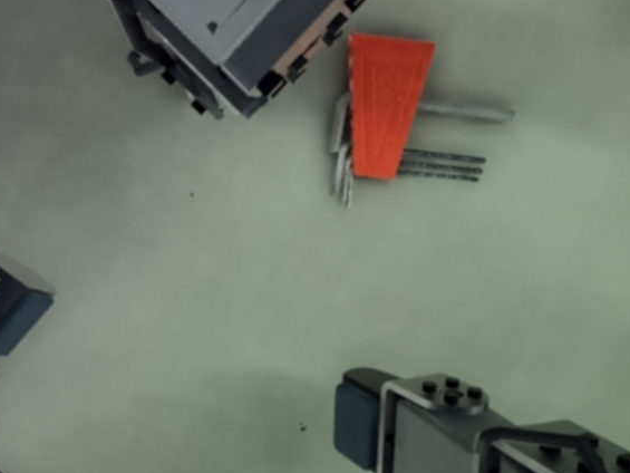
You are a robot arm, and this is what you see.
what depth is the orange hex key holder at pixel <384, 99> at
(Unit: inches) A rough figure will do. Roughly 9 in.
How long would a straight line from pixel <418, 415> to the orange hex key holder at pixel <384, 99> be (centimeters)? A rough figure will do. About 12 cm, straight-line.
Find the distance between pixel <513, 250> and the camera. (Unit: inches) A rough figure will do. Approximately 10 in.
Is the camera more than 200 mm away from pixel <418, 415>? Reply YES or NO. NO
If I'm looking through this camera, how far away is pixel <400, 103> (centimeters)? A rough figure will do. It's roughly 24 cm from the lens.
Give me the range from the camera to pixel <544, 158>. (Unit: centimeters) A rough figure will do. 25 cm from the camera.
